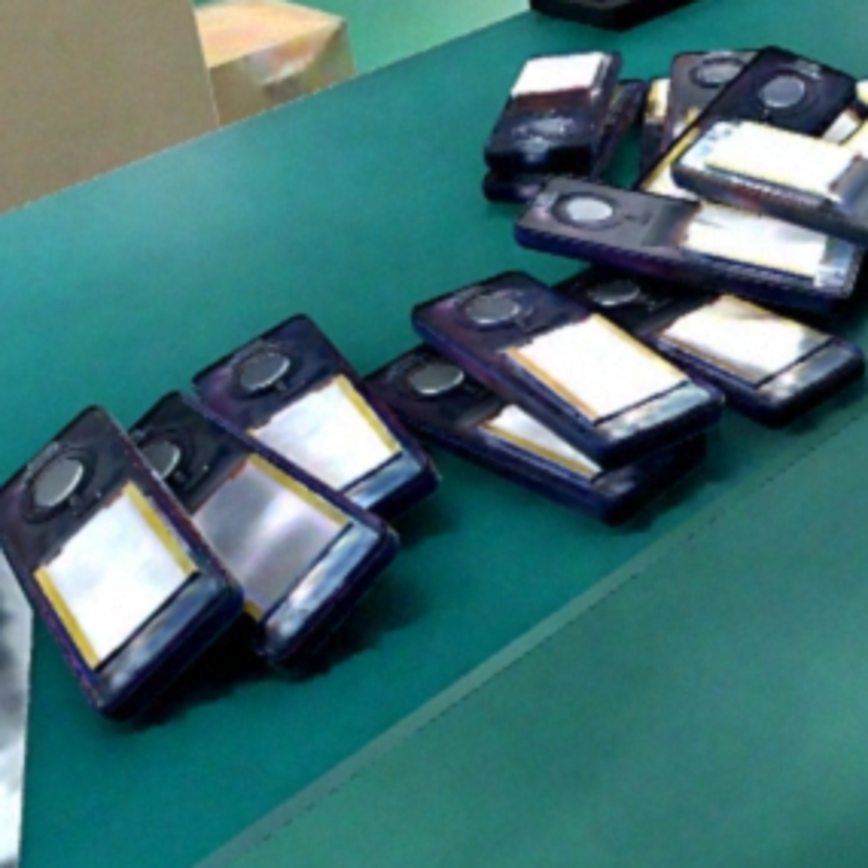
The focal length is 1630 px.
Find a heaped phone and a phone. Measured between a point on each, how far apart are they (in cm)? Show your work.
Heaped phone: at (738, 257), depth ≈ 55.5 cm
Phone: at (86, 571), depth ≈ 43.9 cm
Difference in the image plane ≈ 20.1 cm
Depth difference = 55.5 - 43.9 = 11.6 cm
Straight-line distance = √(difference in the image plane² + depth difference²) = √(20.1² + 11.6²) = 23.2 cm
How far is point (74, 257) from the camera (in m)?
0.67
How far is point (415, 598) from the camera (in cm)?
44.7
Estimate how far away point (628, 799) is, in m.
0.37
